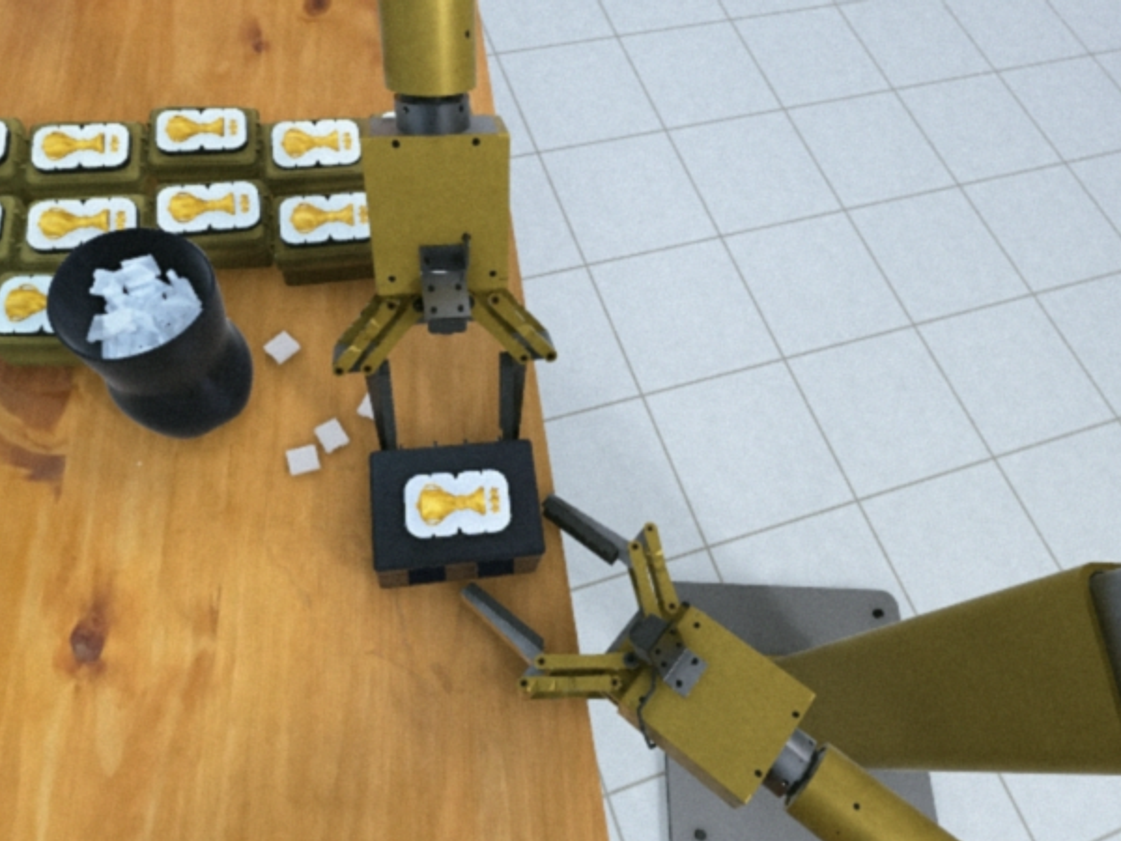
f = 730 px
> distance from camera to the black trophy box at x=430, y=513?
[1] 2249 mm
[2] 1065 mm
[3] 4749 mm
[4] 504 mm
[4]
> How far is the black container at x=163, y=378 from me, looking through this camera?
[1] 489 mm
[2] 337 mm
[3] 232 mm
[1]
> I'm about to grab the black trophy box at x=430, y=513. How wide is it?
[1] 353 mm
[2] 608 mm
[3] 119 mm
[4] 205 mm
[3]
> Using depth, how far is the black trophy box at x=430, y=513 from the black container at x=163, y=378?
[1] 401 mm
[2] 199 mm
[2]
